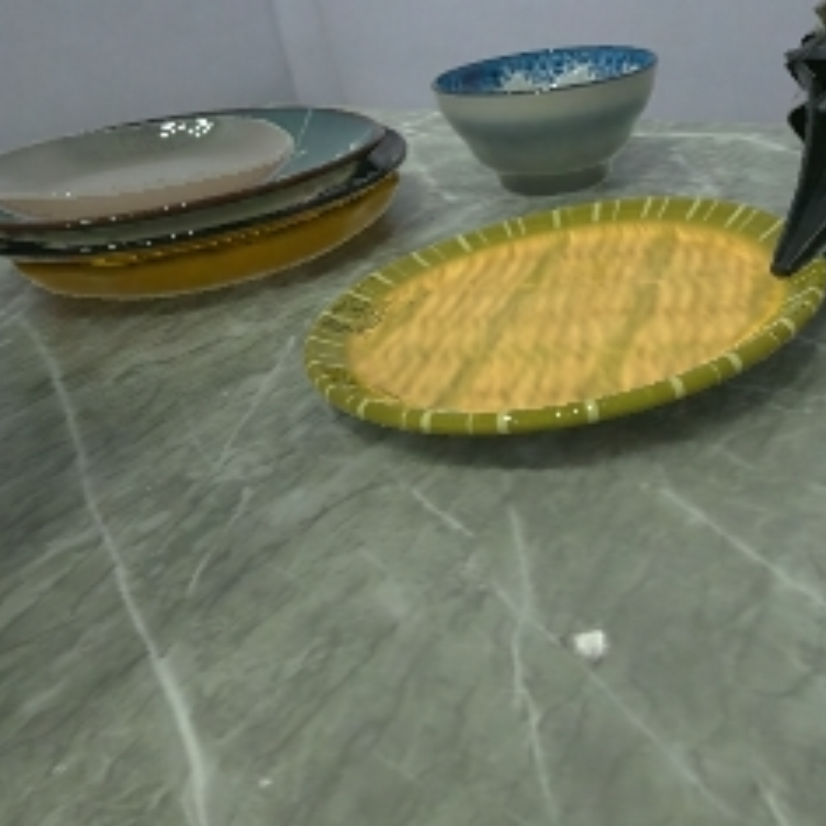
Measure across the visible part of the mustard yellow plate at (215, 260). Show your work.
Actual span ≈ 15.5 cm
Opposite edges: (46, 290), (384, 210)
Span in the image = sqrt((384 - 46)^2 + (290 - 210)^2) = 347 px
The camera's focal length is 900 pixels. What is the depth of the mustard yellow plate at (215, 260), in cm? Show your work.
Depth = focal length * actual span / span in the image = 900 * 15.5 / 347 = 40.2 cm
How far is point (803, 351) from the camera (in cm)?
29.9
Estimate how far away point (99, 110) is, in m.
0.729
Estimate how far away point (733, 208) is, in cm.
35.0
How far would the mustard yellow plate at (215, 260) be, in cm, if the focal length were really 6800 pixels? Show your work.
Depth = focal length * actual span / span in the image = 6800 * 15.5 / 347 = 303.7 cm
